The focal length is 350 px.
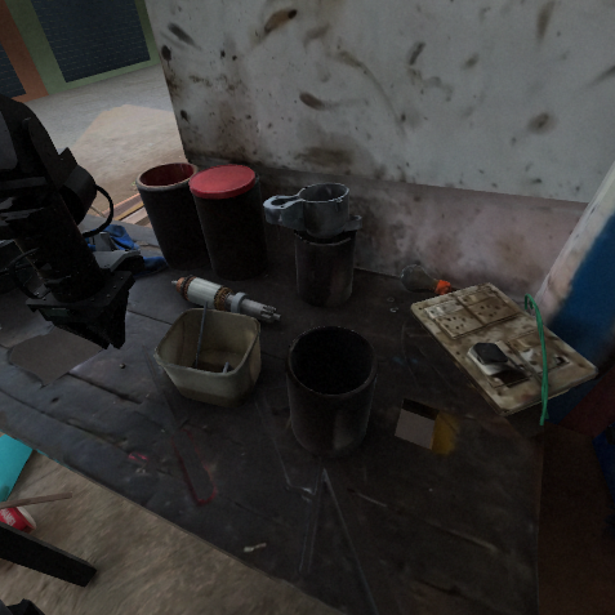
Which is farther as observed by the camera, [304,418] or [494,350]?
[494,350]

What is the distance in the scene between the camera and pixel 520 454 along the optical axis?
16.04 inches

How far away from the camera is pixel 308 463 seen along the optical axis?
40.1 cm

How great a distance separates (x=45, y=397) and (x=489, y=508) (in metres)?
0.571

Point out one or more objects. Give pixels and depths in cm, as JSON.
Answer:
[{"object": "grey motor housing", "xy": [322, 209], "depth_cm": 48.9}, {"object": "tin", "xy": [235, 245], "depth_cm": 59.3}, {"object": "dark empty cylinder", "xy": [339, 396], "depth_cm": 32.1}, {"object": "dark metal cylinder", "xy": [334, 270], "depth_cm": 53.6}, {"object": "dirty beige plastic tub", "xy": [240, 341], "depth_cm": 49.5}, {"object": "dirty switch board", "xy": [493, 311], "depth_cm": 49.7}]

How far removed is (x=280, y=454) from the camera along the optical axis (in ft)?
1.342

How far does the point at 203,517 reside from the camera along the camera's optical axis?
0.360m

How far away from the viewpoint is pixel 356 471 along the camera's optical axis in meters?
0.395

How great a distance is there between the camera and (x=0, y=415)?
17.71 inches

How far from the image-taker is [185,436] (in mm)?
426

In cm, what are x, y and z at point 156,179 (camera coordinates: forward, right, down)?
(63.5, -28.0, -23.6)

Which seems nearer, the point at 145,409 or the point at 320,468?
the point at 320,468

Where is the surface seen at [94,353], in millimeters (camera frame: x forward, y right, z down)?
(526, -333, 72)

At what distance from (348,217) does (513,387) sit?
308 millimetres

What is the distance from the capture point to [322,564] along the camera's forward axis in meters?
0.332

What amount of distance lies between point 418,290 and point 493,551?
0.381 m
